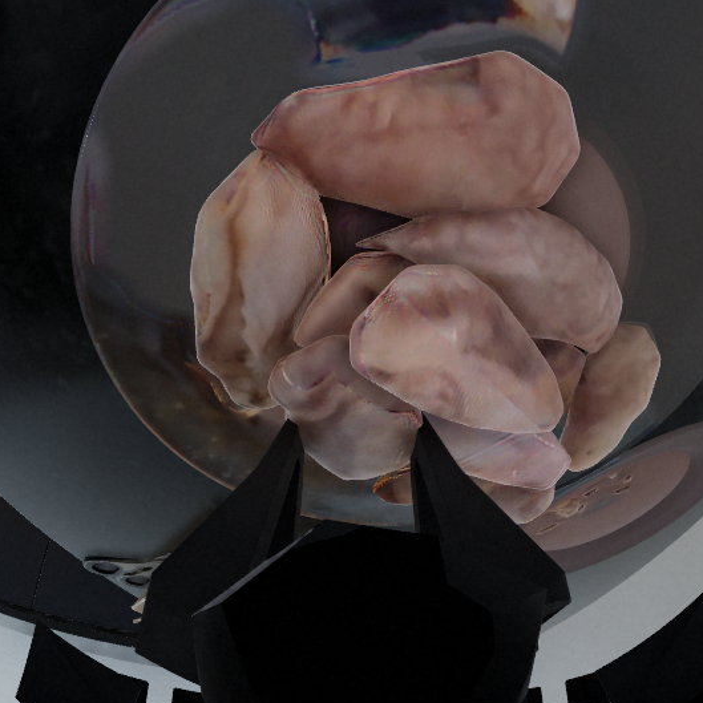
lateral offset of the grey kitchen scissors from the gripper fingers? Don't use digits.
twenty-two centimetres left
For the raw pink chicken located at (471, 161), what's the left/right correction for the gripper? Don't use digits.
three centimetres right
